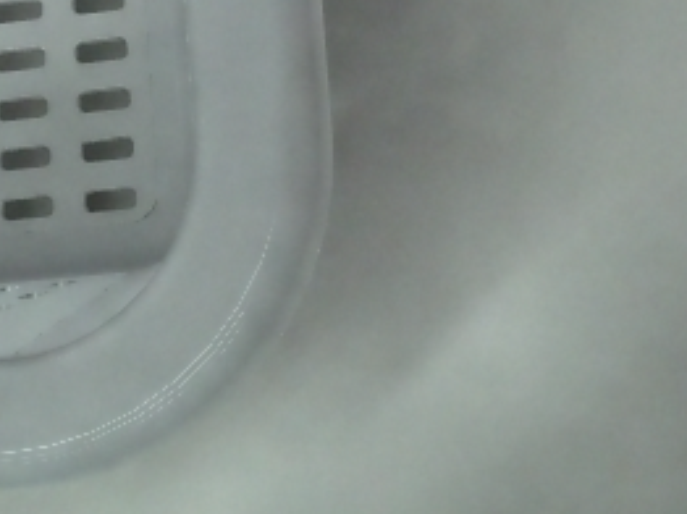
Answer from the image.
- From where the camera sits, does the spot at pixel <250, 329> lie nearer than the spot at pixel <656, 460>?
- Yes
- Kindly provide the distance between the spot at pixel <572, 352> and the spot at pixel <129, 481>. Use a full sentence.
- From the spot at pixel <572, 352> to the spot at pixel <129, 481> it is 0.087 m.
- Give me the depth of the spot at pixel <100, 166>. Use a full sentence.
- In this image, the depth of the spot at pixel <100, 166> is roughly 0.263 m.
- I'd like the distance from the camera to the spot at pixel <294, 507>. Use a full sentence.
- The spot at pixel <294, 507> appears at a camera distance of 0.263 m.
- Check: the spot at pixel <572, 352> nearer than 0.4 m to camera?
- Yes
